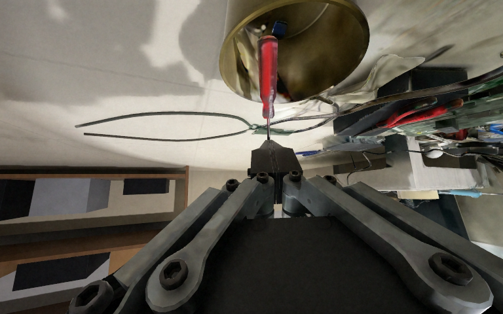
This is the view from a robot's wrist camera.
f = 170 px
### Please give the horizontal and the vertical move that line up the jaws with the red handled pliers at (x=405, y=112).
Needs 7.7 inches right and 0.1 inches up to point at the red handled pliers at (x=405, y=112).

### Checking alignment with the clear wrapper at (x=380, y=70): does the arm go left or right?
I'd say right.

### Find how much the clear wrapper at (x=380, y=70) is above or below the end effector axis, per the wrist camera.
Nudge it 2.1 inches up.

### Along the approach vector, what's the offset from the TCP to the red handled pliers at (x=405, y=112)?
Close to 4.2 inches.

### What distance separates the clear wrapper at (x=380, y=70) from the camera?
8.0 inches.

